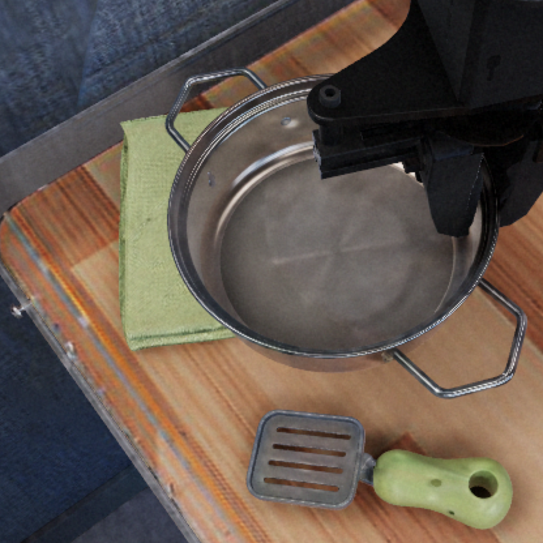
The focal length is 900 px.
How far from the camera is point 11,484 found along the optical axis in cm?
72.2

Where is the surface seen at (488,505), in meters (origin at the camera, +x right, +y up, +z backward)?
(0.071, -0.077, -0.289)

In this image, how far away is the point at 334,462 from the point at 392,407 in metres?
0.04

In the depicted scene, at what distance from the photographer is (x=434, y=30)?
23.6 cm

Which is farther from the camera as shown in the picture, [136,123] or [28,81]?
[28,81]

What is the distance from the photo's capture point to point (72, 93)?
45.1 centimetres

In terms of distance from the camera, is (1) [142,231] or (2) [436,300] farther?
(1) [142,231]

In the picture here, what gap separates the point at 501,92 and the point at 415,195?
0.279 ft

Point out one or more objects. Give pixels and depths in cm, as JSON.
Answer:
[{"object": "spatula", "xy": [413, 475], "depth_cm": 29.9}, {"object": "silver metal pot", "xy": [236, 212], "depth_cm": 31.1}]

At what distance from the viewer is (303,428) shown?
1.034 ft

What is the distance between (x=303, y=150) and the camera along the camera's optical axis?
0.32 meters

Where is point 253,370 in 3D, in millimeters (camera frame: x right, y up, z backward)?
(-7, -37, -339)

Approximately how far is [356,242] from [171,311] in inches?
3.26

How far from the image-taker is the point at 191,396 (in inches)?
13.23

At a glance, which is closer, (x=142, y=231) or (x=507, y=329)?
(x=507, y=329)

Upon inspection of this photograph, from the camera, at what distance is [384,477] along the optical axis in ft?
0.99

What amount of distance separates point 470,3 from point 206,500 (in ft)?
0.64

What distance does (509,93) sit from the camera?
22.6 centimetres
